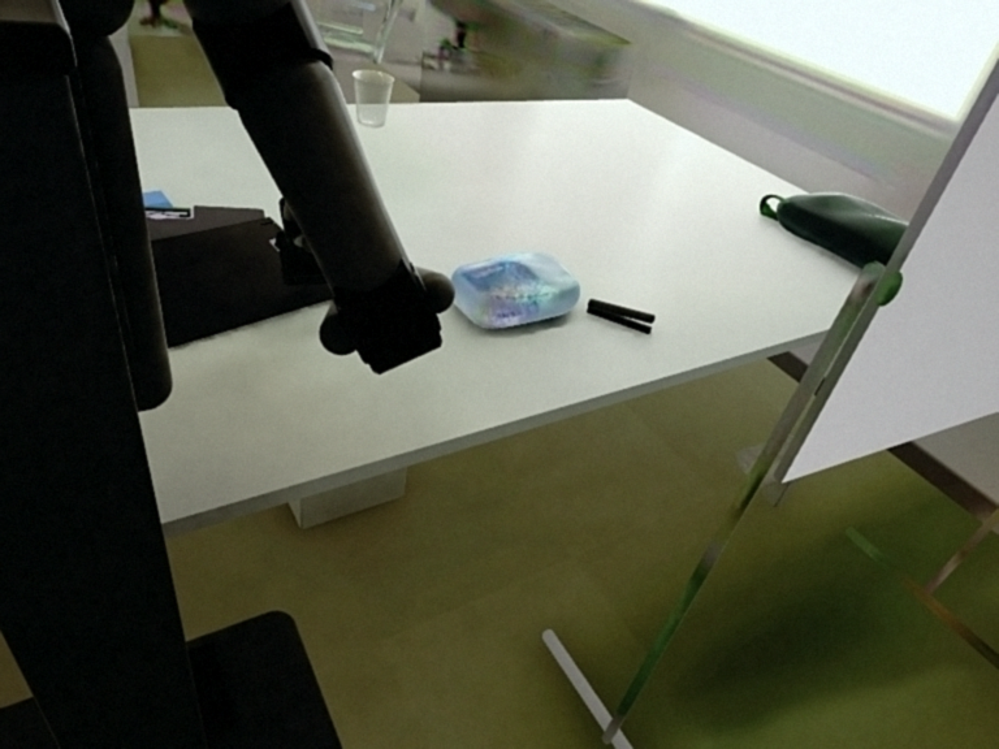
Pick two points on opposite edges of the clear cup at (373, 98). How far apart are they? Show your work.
Real size: about 13.7 cm
Opposite edges: (373, 70), (373, 128)
Apparent size = 128 - 70 = 58 px
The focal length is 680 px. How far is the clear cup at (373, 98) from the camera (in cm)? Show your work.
Distance from the camera = focal length * real size / apparent size = 680 * 13.7 / 58 = 160.6 cm
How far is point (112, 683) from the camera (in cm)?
51.9
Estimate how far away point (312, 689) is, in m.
1.110
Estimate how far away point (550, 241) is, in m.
1.299
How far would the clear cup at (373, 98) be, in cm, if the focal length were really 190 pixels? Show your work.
Distance from the camera = focal length * real size / apparent size = 190 * 13.7 / 58 = 44.9 cm
